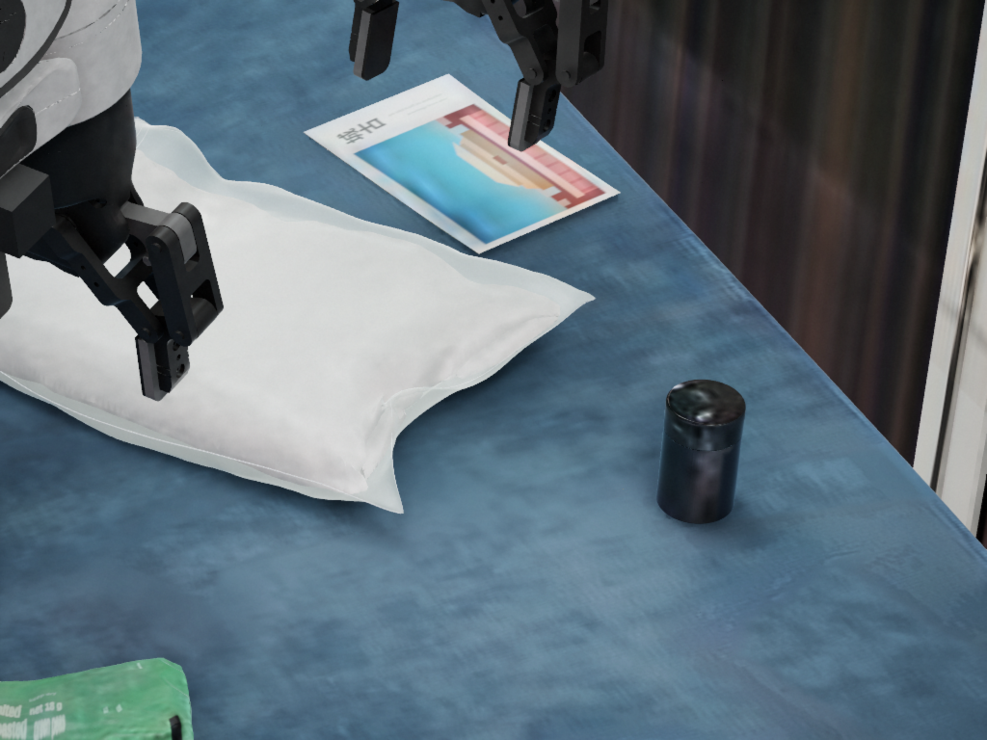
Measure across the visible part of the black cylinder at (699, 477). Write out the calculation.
Physical size ~ 3.5 cm
Opposite edges: (658, 473), (736, 482)
Size in pixels = sqrt((736 - 658)**2 + (482 - 473)**2) = 79 px
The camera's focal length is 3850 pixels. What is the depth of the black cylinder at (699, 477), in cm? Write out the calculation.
Depth = focal length * physical size / size in pixels = 3850 * 3.5 / 79 = 170.6 cm
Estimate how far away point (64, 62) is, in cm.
152.1
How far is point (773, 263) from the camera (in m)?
2.182
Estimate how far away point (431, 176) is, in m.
1.962
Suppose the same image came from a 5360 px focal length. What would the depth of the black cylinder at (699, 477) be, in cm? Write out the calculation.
Depth = focal length * physical size / size in pixels = 5360 * 3.5 / 79 = 237.5 cm
